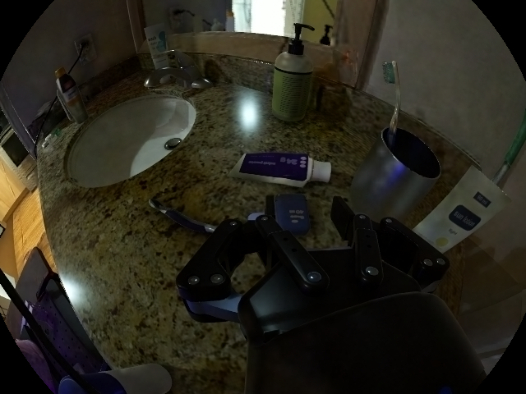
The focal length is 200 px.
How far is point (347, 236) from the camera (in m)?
0.132
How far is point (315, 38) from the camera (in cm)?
28.2
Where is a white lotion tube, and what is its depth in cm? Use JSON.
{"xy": [474, 196], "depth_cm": 8.1}
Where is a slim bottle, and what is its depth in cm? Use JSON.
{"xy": [69, 93], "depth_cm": 30.3}
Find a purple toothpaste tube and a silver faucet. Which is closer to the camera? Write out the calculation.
Purple toothpaste tube: pixel (253, 165), depth ≈ 27.2 cm
Silver faucet: pixel (191, 73), depth ≈ 42.8 cm
Compare the depths: 27.2 < 42.8
Answer: purple toothpaste tube
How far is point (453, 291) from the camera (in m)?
0.166
